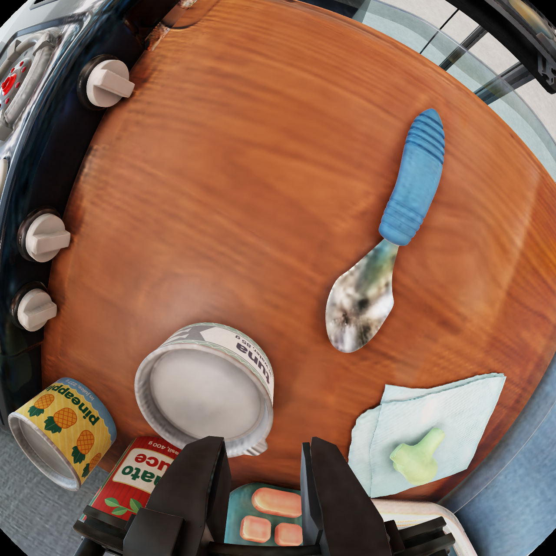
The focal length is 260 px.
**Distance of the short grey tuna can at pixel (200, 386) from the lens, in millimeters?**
109 mm

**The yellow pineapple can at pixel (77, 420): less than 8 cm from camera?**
no

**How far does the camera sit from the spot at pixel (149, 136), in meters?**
0.111 m

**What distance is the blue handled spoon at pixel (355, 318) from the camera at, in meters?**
0.120 m

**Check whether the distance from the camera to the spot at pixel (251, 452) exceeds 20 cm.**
no

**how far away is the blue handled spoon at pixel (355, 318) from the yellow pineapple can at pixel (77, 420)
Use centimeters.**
17.9 cm

